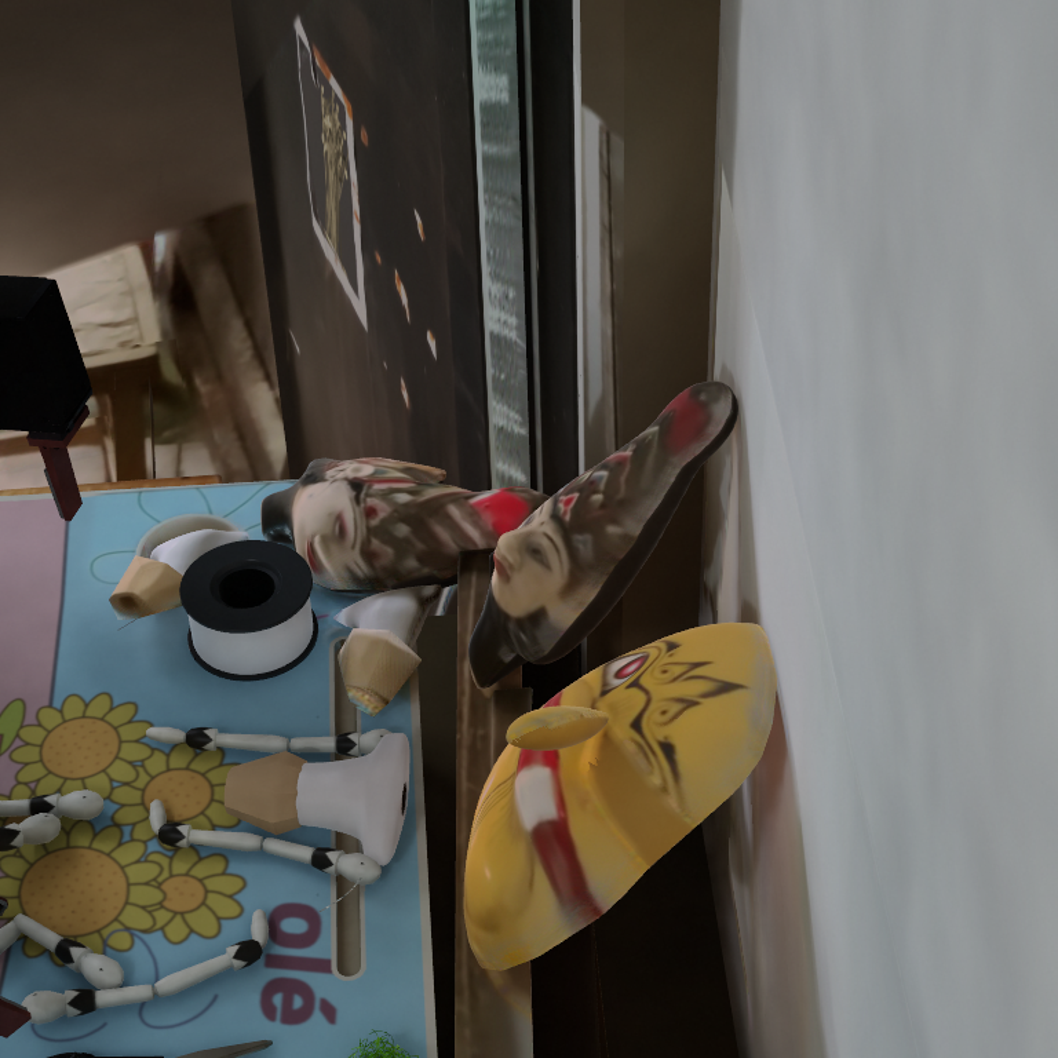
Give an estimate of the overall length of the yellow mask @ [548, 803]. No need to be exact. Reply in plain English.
0.2 m.
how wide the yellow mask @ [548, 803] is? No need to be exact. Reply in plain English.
It measures about 0.1 m.
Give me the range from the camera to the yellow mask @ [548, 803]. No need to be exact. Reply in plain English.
About 1.2 m from the camera.
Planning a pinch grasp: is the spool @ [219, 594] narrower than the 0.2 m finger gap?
Yes
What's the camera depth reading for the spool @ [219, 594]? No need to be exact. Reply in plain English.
The depth is 1.5 m.
